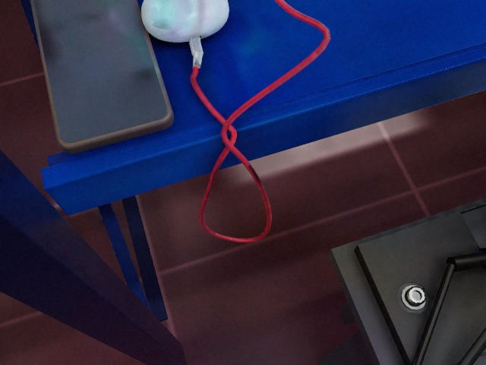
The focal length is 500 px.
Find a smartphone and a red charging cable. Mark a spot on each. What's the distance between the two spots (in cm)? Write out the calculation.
Smartphone: pixel (97, 71), depth ≈ 34.4 cm
Red charging cable: pixel (196, 49), depth ≈ 34.8 cm
Difference across the image ≈ 7.0 cm
Depth difference = 34.8 - 34.4 = 0.4 cm
Distance = sqrt(difference across the image^2 + depth difference^2) = sqrt(7.0^2 + 0.4^2) = 7.0 cm
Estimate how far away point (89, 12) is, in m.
0.37
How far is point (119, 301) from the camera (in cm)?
46.7
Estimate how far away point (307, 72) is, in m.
0.36
